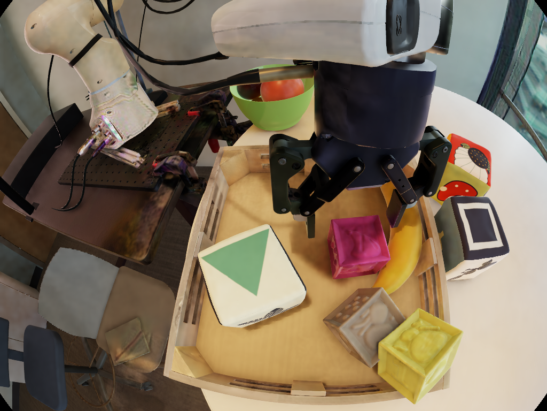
Tell me the distance between the camera and the swivel chair @ (53, 340). Use mm. -> The depth is 576 millimeters.
Tell me the distance between the camera and the brownish green square @ (131, 342). Use mm. -> The depth is 754 millimeters.
Tell me the distance between the camera and the light grey chair @ (90, 296). Use mm. -> The depth is 791 millimeters.
Tell me the distance between the camera and the grey brown block @ (354, 332). Use mm. -> The depth is 166 millimeters.
Tell me the distance between the camera and the yellow block @ (403, 366). Use mm. -> The depth is 127 millimeters.
Tell me the distance between the camera and the magenta block @ (368, 251). Use mm. -> The depth is 210 millimeters.
